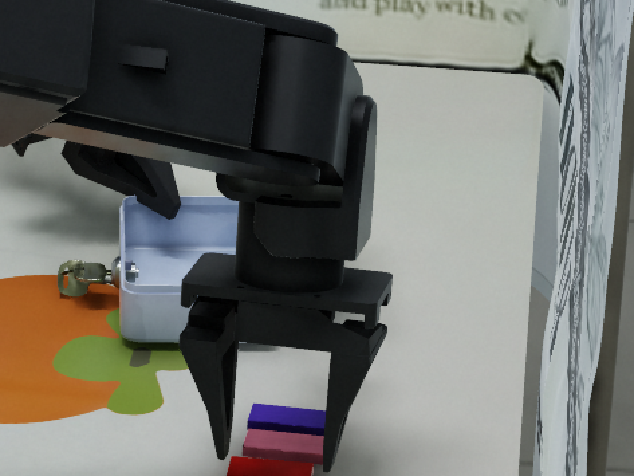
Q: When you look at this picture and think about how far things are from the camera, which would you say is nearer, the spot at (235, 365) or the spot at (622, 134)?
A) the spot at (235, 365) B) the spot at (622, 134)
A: A) the spot at (235, 365)
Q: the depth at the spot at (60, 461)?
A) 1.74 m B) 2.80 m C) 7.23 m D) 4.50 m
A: A) 1.74 m
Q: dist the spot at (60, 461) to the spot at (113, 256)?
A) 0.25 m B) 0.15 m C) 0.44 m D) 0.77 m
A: A) 0.25 m
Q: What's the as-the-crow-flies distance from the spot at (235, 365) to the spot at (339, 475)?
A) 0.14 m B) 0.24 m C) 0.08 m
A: C) 0.08 m
